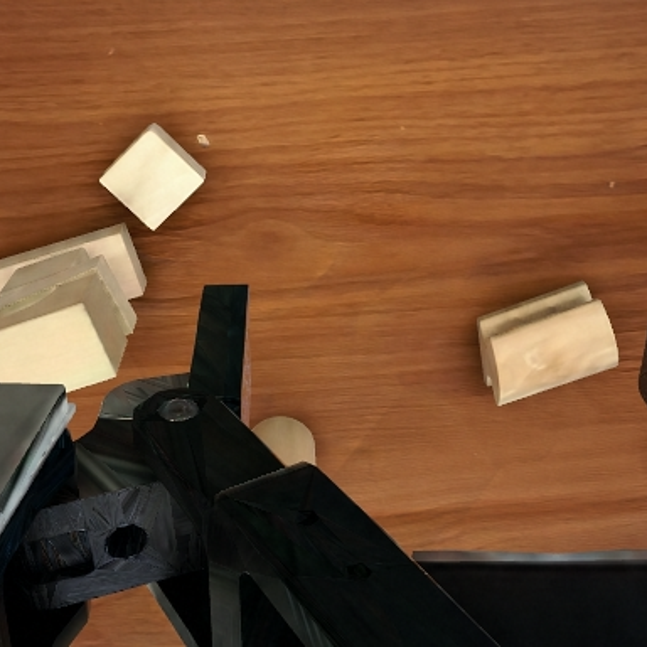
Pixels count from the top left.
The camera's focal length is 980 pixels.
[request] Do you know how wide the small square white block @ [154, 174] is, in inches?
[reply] 1.2in
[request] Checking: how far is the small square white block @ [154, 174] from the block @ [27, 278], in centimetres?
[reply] 6.3cm
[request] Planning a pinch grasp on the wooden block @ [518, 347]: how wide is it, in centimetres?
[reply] 3.9cm
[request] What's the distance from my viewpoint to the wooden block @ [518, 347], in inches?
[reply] 15.6in
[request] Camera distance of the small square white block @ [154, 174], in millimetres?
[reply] 382mm
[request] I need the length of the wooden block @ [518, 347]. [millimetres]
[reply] 56mm
